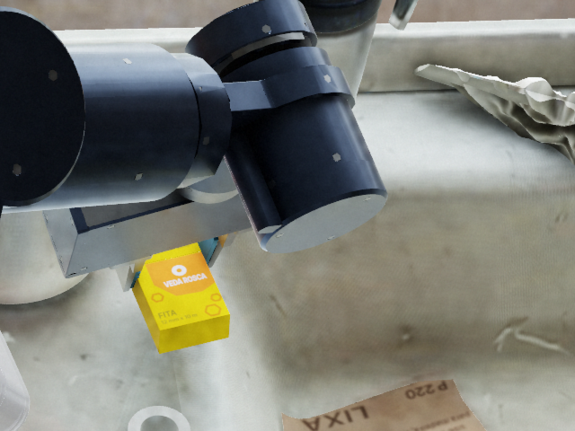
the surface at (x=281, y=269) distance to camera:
5 feet
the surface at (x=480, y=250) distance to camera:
5 feet
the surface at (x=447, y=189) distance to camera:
5 feet
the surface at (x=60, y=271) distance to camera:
5 feet
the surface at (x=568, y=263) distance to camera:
5 feet
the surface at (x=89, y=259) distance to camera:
4 feet
